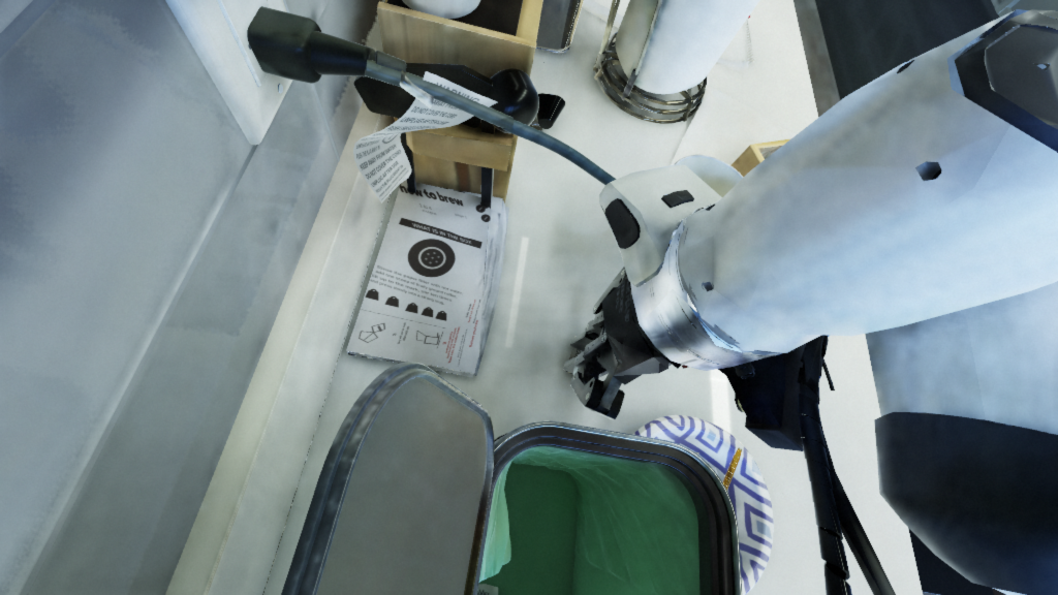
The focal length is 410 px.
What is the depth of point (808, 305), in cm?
15.8
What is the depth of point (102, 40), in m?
0.137
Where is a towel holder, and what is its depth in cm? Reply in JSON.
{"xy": [607, 43], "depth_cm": 56.4}
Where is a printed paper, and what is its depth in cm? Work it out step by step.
Position in the image: (414, 272)
Edge pixels: (374, 266), (498, 290)
Apparent span = sqrt((498 - 374)^2 + (290 - 266)^2) = 126 px
Actual span: about 12.9 cm
Distance from the camera = focal length * actual span / apparent span = 410 * 12.9 / 126 = 42.0 cm
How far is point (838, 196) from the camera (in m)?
0.136
